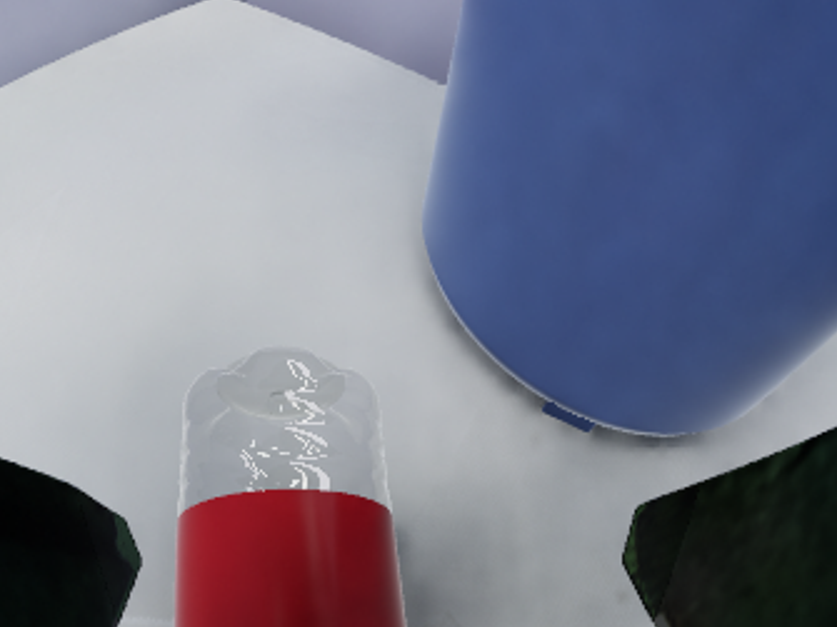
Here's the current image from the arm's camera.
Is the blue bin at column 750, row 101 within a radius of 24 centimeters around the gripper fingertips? Yep
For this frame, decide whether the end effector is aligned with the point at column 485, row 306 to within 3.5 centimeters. Nope
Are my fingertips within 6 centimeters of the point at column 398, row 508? Nope
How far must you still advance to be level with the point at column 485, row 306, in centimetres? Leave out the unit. 14.6
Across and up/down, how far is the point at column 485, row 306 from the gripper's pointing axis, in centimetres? right by 5.1; down by 1.2
